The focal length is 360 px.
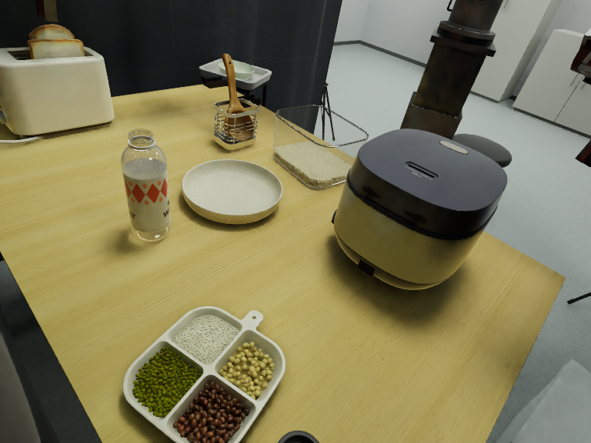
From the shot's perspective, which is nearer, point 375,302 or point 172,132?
point 375,302

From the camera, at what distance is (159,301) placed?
0.54m

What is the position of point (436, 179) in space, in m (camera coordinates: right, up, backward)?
(0.216, 0.064, -0.548)

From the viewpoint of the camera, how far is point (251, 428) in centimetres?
42.6

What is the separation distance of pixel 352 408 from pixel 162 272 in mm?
351

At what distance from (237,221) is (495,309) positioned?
0.49 meters

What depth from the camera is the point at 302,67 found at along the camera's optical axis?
80.44 inches

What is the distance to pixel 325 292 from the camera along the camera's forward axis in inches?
23.91

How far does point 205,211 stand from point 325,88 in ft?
6.15

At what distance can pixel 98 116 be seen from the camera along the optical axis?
892 mm

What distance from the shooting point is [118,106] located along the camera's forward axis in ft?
3.37

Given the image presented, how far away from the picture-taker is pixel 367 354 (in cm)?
52.7

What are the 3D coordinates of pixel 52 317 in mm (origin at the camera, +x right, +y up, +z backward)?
(-335, -132, -495)

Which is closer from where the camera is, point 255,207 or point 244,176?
point 255,207

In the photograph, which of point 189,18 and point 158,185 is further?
point 189,18

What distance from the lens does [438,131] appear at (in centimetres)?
97.3

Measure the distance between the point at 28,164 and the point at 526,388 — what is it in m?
1.74
